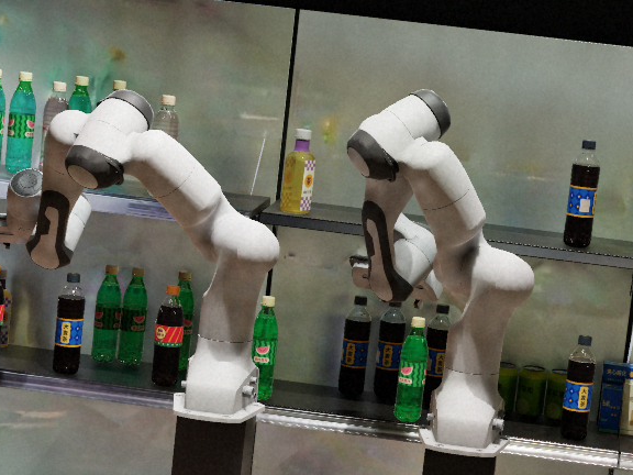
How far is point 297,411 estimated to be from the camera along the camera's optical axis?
459.5cm

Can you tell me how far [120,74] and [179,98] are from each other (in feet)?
0.51

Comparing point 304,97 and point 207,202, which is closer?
point 207,202

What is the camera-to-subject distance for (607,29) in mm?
4691

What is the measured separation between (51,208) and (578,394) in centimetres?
127.6

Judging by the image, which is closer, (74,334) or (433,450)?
(433,450)

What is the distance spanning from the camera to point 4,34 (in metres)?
4.86

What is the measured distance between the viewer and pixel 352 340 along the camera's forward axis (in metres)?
4.76

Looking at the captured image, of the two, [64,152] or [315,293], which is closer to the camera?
[64,152]

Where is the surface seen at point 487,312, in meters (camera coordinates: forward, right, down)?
(3.927, 0.333, 0.146)

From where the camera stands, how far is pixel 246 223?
3.97 metres

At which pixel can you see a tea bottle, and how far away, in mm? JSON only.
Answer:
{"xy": [300, 166], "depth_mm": 4543}

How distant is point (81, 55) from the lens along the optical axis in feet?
15.90

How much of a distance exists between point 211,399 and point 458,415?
485 millimetres

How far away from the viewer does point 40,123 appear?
4.88 m

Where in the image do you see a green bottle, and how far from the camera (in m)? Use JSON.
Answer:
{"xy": [411, 383], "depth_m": 4.555}

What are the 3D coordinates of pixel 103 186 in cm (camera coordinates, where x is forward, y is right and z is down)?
(392.6, -41.3, -9.9)

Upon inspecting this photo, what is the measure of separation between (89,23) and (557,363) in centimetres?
137.9

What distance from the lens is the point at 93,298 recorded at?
491.9cm
